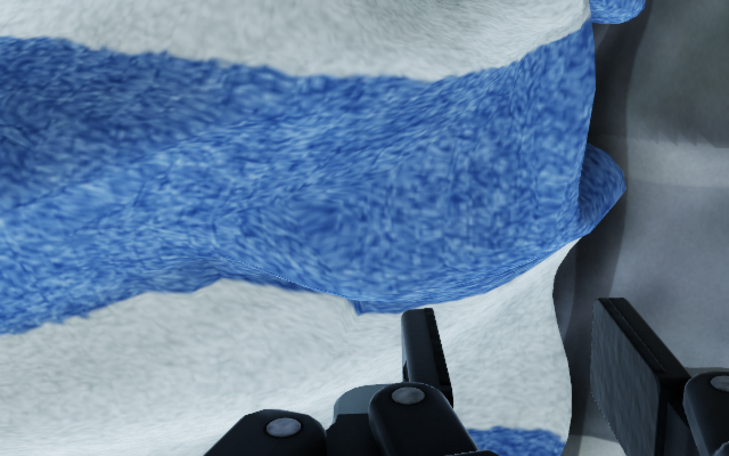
Question: need to line up on pixel (616, 60), how much each way
Answer: Move the gripper 2.9 centimetres to the right and 5.3 centimetres up.

Question: I need to point straight at pixel (563, 270). How much left/right, how much up/down?
Answer: Shift 2.0 centimetres to the right and 0.2 centimetres up.

Question: does the gripper's pointing line pass within 3 centimetres of pixel (694, 294)
Answer yes or no.
Answer: no

